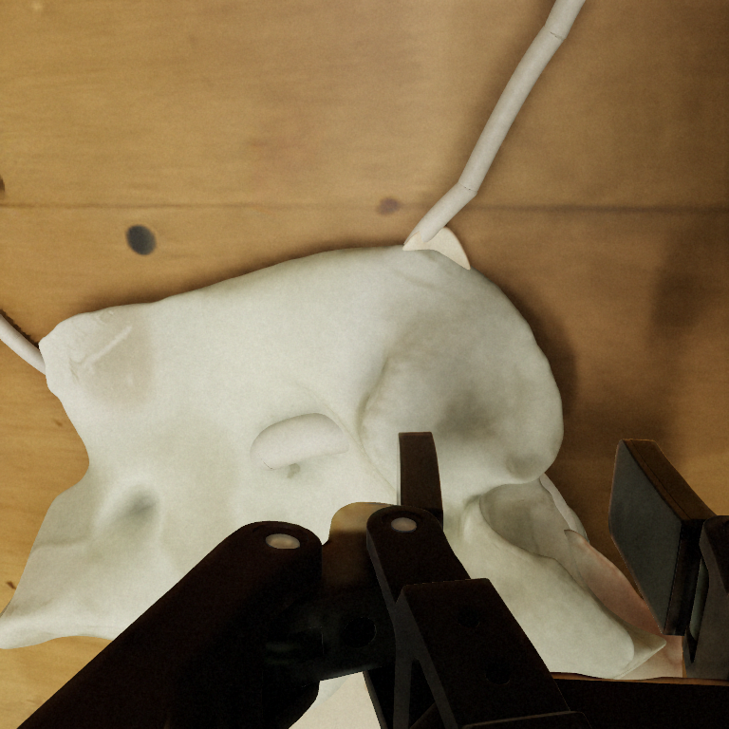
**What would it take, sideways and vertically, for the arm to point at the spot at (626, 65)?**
2.4 centimeters to the right and 8.6 centimeters up

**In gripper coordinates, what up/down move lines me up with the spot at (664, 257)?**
4.2 centimeters up

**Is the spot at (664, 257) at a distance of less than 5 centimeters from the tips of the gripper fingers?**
No

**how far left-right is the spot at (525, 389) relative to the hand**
0.6 centimeters to the right

